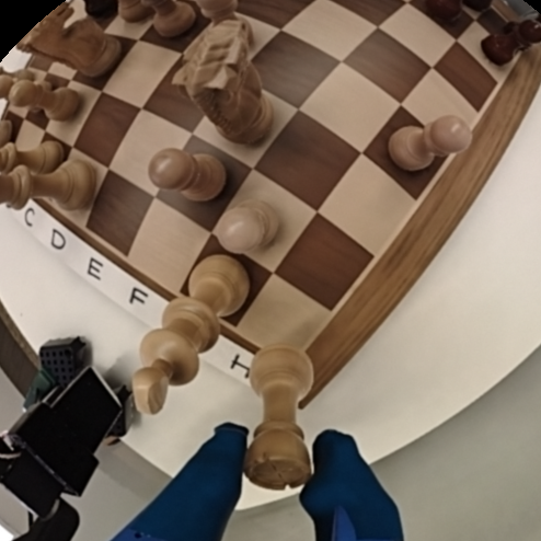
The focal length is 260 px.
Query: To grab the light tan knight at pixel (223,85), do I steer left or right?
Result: Left for the light tan knight at pixel (223,85).
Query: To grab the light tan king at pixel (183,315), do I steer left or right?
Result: Left for the light tan king at pixel (183,315).
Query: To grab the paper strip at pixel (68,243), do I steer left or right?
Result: Left for the paper strip at pixel (68,243).
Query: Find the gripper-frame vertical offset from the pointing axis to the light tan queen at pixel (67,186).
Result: In the gripper's own frame, the vertical correction needed to align with the light tan queen at pixel (67,186) is 9.0cm up.
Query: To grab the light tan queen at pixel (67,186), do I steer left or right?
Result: Left for the light tan queen at pixel (67,186).
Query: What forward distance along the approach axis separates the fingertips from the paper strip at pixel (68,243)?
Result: Something like 7.4cm.
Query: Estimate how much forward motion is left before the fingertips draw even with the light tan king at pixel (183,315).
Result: About 2.0cm, forward only.
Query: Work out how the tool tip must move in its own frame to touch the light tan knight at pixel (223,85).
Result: Go 2.0cm to the left, 10.0cm up and 1.3cm forward.
